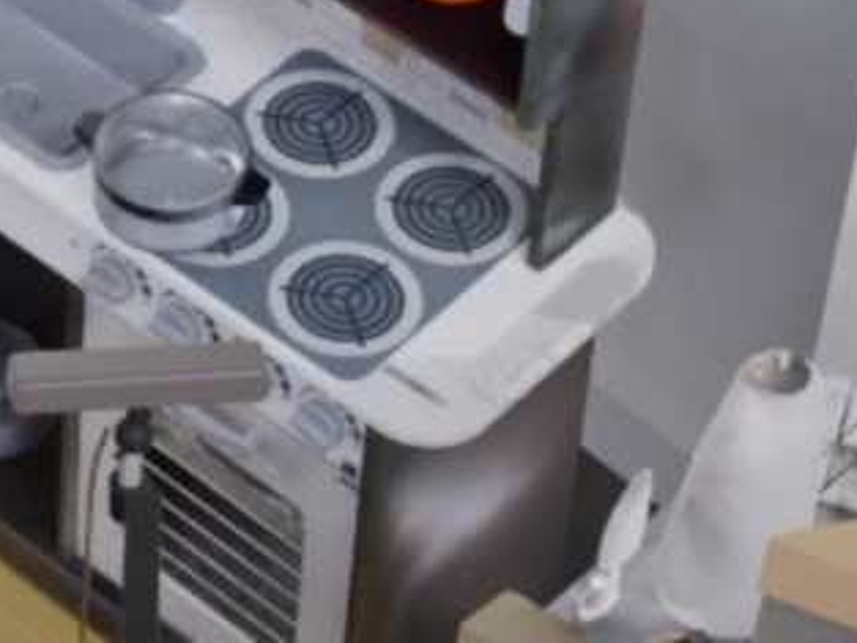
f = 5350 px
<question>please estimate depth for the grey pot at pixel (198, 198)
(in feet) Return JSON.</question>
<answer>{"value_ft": 13.6}</answer>
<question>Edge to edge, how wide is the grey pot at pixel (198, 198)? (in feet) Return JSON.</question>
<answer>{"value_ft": 0.4}</answer>
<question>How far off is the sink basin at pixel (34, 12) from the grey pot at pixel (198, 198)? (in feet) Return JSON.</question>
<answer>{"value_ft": 1.0}</answer>
